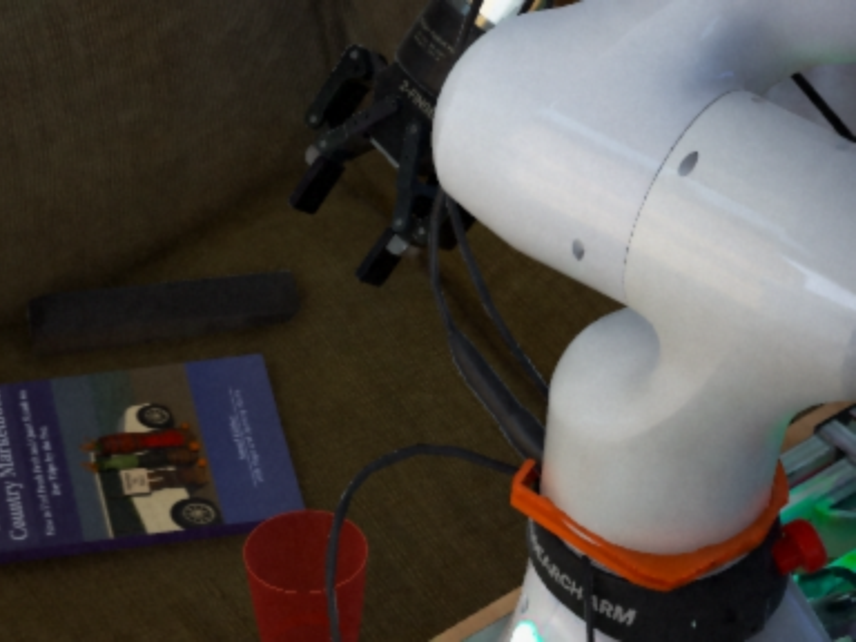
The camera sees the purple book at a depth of 2.5m.
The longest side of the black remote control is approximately 0.2m.
